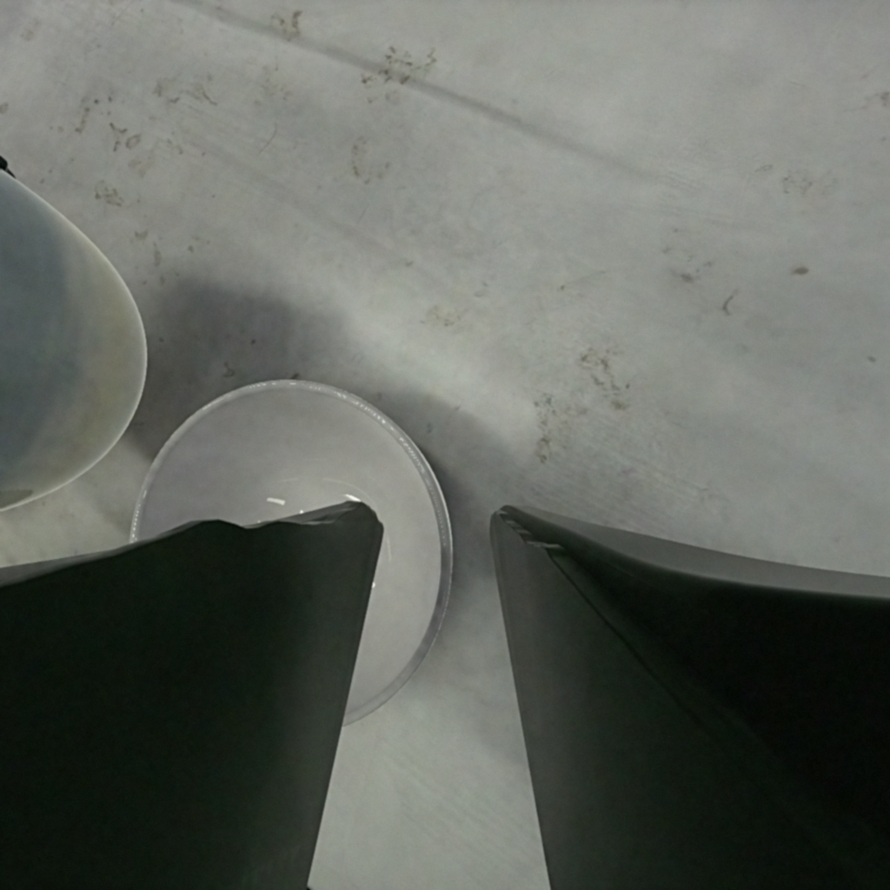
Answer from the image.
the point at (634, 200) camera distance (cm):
14.9
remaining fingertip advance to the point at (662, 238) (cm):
10.8
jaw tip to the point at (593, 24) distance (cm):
22.5
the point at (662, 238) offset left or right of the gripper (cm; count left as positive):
-9.5
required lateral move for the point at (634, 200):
right
